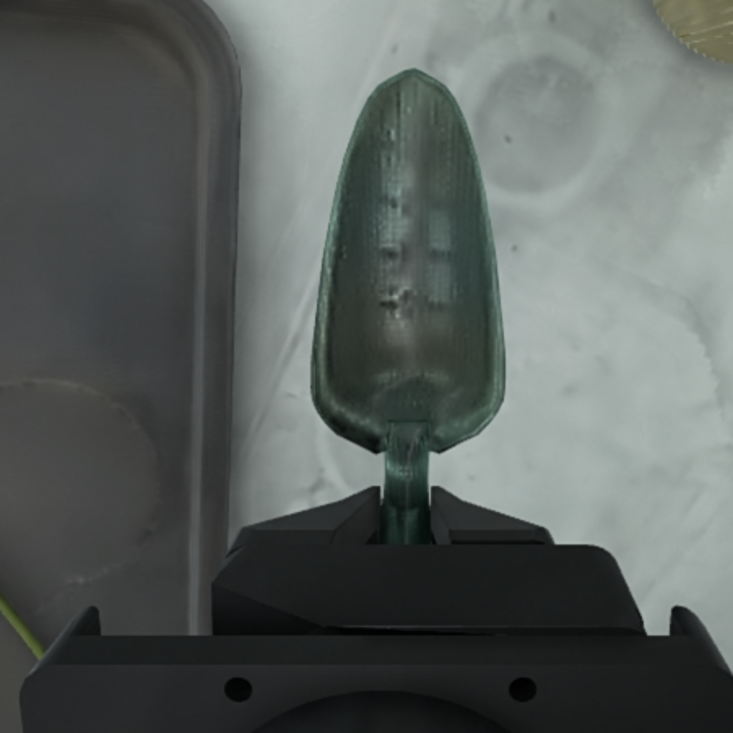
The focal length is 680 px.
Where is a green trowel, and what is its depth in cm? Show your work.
Position in the image: (407, 270)
Edge pixels: (317, 306), (500, 306)
Size in the image = 500 − 317 = 183 px
True size ≈ 4.7 cm
Depth = focal length × true size / size in the image = 680 × 4.7 / 183 = 17.5 cm
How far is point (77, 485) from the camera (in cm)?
29.6
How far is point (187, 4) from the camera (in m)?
0.243
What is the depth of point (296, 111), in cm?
27.0
